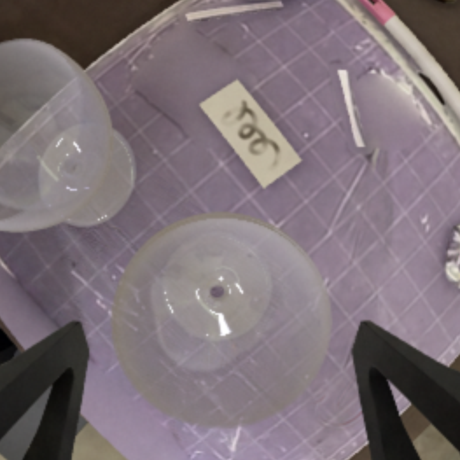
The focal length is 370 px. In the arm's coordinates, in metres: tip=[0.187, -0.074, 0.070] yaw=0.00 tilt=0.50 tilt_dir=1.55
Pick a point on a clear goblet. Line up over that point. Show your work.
Clear goblet: at (168, 289)
Spot straight below the gripper: (216, 290)
Offset right in the image ≈ -0.024 m
Offset up in the image ≈ 0.006 m
Image right, in the arm's axes = (cos(yaw), sin(yaw)) = (cos(0.00), sin(0.00)) = (1.000, 0.000)
Image up, in the arm's axes = (-sin(yaw), cos(yaw)) = (0.000, 1.000)
Move = offset right × image right + offset up × image up = -0.024 × (1.000, 0.000) + 0.006 × (0.000, 1.000) = (-0.024, 0.006) m
Goal = tip + move = (0.187, -0.074) + (-0.024, 0.006) = (0.163, -0.068) m
Distance to move = √((-0.024)² + 0.006²) = 0.025 m
Lined up before the move (within 0.02 m)? 0.025 ≥ 0.02, so no
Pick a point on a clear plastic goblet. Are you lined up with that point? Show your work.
Clear plastic goblet: at (53, 123)
Spot straight below the gripper: (216, 290)
Offset right in the image ≈ -0.089 m
Offset up in the image ≈ 0.094 m
Image right, in the arm's axes = (cos(yaw), sin(yaw)) = (cos(0.00), sin(0.00)) = (1.000, 0.000)
Image up, in the arm's axes = (-sin(yaw), cos(yaw)) = (0.000, 1.000)
Move = offset right × image right + offset up × image up = -0.089 × (1.000, 0.000) + 0.094 × (0.000, 1.000) = (-0.089, 0.094) m
Goal = tip + move = (0.187, -0.074) + (-0.089, 0.094) = (0.098, 0.020) m
Distance to move = √((-0.089)² + 0.094²) = 0.129 m
Lined up (within 0.02 m)? 0.129 ≥ 0.02, so no
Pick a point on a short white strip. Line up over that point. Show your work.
Short white strip: at (270, 4)
Spot straight below the gripper: (216, 290)
Offset right in the image ≈ 0.037 m
Offset up in the image ≈ 0.196 m
Image right, in the arm's axes = (cos(yaw), sin(yaw)) = (cos(0.00), sin(0.00)) = (1.000, 0.000)
Image up, in the arm's axes = (-sin(yaw), cos(yaw)) = (0.000, 1.000)
Move = offset right × image right + offset up × image up = 0.037 × (1.000, 0.000) + 0.196 × (0.000, 1.000) = (0.037, 0.196) m
Goal = tip + move = (0.187, -0.074) + (0.037, 0.196) = (0.224, 0.122) m
Distance to move = √(0.037² + 0.196²) = 0.199 m
Lined up before the move (within 0.02 m)? 0.199 ≥ 0.02, so no
